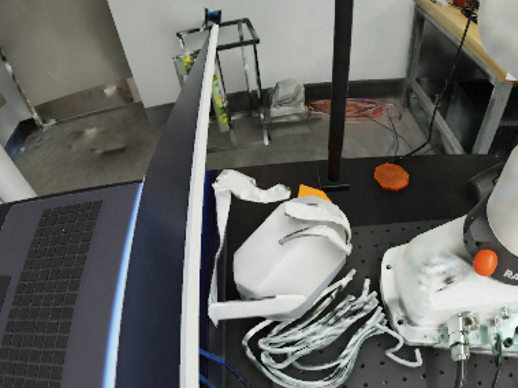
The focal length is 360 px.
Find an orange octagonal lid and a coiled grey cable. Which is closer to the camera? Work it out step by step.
Orange octagonal lid: at (391, 174), depth ~ 62.9 cm
Coiled grey cable: at (331, 331), depth ~ 43.3 cm
Comparison: 43.3 < 62.9
Answer: coiled grey cable
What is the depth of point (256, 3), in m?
1.643
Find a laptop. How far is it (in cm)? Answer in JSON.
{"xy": [112, 314], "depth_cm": 37.9}
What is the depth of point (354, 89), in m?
2.142
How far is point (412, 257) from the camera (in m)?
0.414
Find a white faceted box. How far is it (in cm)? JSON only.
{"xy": [274, 287], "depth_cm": 40.9}
